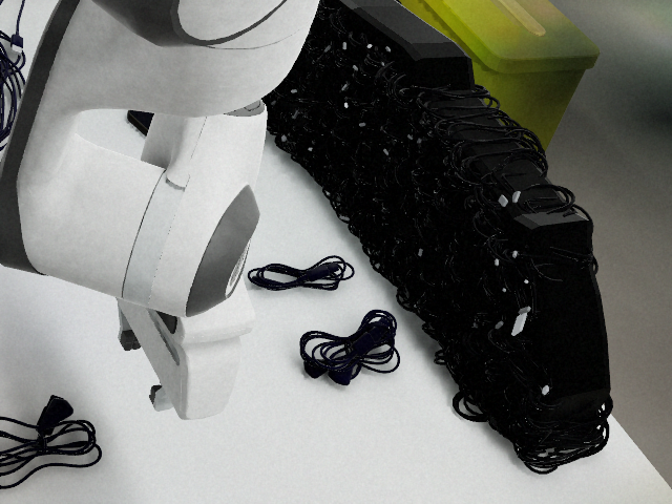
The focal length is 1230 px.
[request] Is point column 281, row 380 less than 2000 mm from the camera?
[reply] yes
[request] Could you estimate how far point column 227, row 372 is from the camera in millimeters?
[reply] 947 mm
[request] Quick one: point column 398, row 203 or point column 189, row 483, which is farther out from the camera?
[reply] point column 398, row 203
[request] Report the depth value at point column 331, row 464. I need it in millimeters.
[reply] 1108 mm
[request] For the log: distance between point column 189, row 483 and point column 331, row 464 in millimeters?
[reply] 134 mm
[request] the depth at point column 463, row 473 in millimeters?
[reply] 1140 mm
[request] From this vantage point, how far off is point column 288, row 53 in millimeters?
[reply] 643 mm
